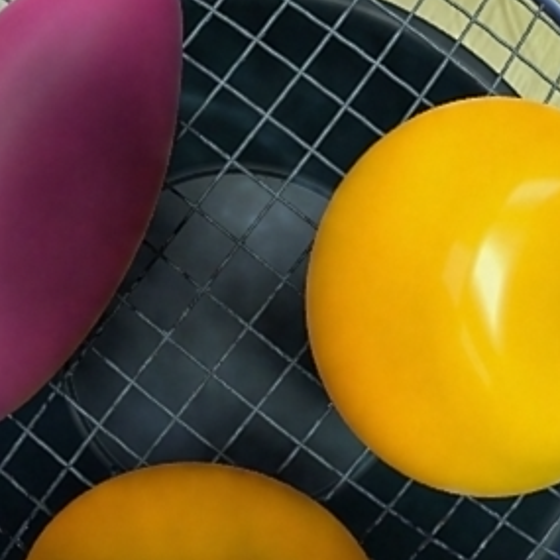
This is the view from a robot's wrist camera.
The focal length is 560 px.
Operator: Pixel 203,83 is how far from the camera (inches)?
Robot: 7.3 in.
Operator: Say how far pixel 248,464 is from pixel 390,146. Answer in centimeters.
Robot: 17.6 cm.
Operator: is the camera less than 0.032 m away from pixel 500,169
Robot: No.
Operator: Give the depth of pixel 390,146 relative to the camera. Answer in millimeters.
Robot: 90 mm.
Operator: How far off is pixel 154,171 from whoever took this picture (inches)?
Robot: 4.1 in.
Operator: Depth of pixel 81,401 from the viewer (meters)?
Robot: 0.228 m.
